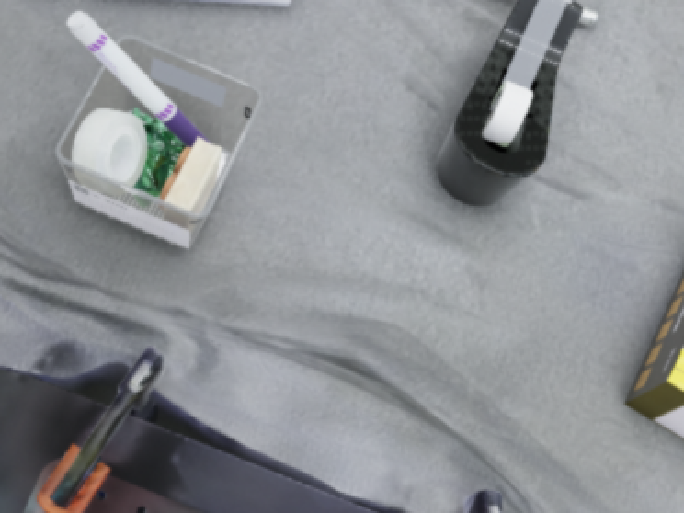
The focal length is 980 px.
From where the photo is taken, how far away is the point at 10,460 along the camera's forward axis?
0.572 meters

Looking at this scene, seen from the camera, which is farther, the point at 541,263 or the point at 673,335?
the point at 541,263

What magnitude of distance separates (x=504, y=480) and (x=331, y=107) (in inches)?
11.21

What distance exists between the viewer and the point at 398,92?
732mm

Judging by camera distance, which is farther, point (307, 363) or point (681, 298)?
point (681, 298)

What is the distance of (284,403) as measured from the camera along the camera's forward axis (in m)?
0.614

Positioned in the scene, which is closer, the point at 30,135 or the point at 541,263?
the point at 30,135

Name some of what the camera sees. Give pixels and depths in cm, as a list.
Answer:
- white marker (100, 43): 58.1 cm
- black tape dispenser (464, 162): 65.3 cm

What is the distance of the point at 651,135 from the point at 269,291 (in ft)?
1.049

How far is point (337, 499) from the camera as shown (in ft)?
1.987

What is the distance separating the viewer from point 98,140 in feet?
1.923

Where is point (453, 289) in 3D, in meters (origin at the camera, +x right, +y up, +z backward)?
(0.074, -0.023, -0.679)

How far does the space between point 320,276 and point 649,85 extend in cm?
31.0

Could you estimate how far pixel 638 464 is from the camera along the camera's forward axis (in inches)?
25.88

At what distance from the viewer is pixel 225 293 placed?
644 millimetres

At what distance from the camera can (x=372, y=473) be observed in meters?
0.606

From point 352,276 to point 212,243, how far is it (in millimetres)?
97

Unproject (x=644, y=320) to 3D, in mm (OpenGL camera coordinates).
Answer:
(206, -44, -700)
